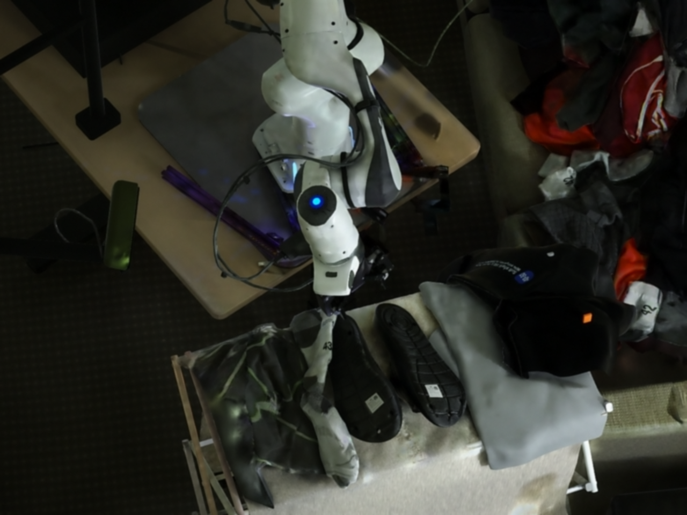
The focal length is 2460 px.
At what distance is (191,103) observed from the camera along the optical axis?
5100 mm

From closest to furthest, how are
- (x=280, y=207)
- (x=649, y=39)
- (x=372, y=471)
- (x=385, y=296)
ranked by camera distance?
(x=372, y=471) < (x=280, y=207) < (x=649, y=39) < (x=385, y=296)

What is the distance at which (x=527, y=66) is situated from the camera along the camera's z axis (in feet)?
18.695

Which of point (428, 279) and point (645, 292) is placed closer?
point (645, 292)

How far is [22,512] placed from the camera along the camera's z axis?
556.5 centimetres

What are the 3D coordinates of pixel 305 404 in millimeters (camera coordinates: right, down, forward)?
(-69, 269, 4509)

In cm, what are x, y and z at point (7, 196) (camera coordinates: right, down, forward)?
(-82.2, -15.0, 602.2)

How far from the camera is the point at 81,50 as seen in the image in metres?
5.066

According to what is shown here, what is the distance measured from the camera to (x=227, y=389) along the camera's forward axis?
178.32 inches

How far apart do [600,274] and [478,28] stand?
3.568 ft

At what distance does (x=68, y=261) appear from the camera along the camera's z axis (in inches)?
233.27

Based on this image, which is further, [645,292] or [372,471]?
[645,292]

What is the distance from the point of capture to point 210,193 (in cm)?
498.3

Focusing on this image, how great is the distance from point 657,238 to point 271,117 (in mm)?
887

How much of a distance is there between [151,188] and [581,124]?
3.404 feet

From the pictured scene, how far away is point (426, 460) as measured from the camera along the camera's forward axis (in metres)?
4.505

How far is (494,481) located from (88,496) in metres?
1.273

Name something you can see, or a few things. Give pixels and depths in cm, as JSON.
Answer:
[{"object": "black slipper", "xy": [430, 383], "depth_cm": 450.9}, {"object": "red clothing", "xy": [621, 134], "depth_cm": 547.2}, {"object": "black garment", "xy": [557, 322], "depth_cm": 463.4}, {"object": "rack", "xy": [205, 469], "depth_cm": 466.6}]
